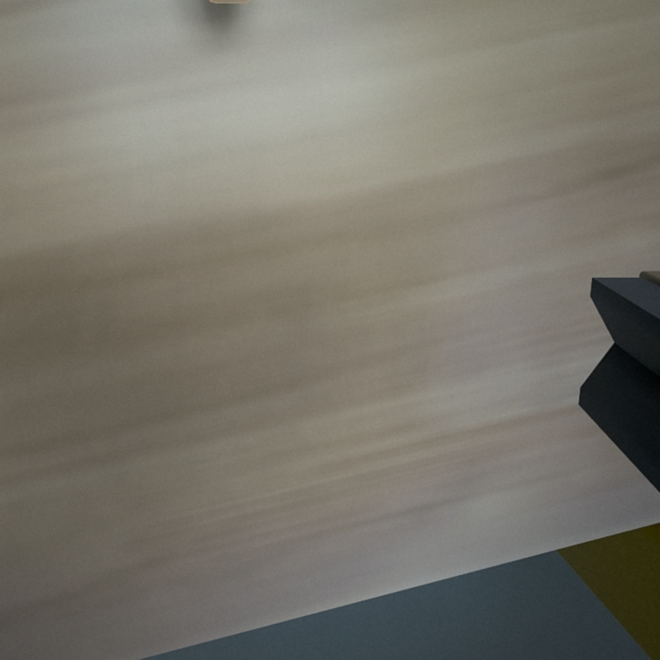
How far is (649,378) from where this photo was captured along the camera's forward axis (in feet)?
0.342

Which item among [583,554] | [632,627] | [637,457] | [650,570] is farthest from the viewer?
[583,554]

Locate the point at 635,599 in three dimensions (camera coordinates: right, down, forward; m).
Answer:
(0.277, 0.244, 0.703)

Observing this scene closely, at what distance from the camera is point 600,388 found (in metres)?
0.114

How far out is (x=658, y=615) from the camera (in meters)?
0.666

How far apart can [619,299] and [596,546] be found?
727 millimetres

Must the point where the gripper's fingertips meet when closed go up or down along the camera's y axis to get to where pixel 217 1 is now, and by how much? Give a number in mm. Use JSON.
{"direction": "up", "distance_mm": 92}

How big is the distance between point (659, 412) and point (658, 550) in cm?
61.4

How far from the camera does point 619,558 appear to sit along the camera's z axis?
71.8 centimetres

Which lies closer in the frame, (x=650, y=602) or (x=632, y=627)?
(x=650, y=602)

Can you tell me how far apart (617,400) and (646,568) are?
2.095ft

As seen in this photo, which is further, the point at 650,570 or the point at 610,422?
the point at 650,570

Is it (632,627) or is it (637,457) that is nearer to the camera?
(637,457)

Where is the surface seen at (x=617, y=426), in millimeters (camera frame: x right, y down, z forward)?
(39, 13, 105)

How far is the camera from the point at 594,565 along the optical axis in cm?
77.7

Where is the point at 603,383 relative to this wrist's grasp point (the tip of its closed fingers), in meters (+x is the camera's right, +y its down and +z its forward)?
(0.048, 0.011, -0.019)

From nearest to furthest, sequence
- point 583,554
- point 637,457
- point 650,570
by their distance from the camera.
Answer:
point 637,457
point 650,570
point 583,554

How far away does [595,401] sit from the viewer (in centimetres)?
11.3

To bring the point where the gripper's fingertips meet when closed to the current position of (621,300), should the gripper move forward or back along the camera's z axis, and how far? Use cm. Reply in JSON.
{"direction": "back", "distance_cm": 2.9}

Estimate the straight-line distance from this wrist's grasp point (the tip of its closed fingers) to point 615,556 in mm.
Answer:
687

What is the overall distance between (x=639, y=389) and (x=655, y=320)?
0.57 inches

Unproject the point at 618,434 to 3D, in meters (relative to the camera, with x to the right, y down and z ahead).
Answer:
(0.039, 0.014, 0.105)

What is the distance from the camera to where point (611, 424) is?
0.351 feet

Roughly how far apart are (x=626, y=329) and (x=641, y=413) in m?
0.012

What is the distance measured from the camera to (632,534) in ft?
2.234

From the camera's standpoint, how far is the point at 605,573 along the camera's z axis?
0.755 meters
